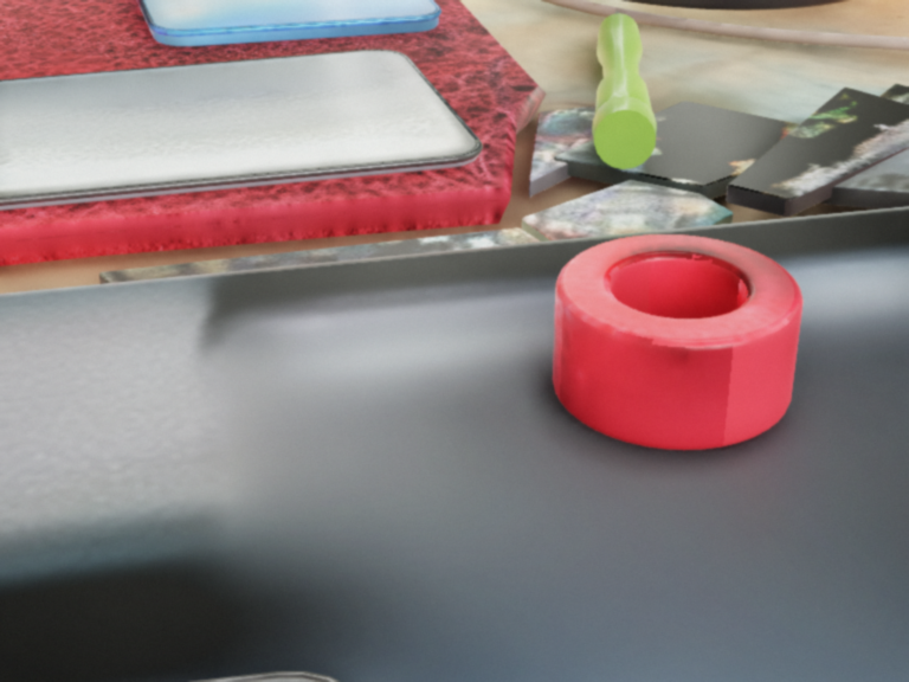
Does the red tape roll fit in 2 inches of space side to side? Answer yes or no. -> yes
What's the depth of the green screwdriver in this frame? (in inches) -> Roughly 14 inches from the viewpoint.
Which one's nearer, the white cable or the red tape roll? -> The nearer one is the red tape roll.
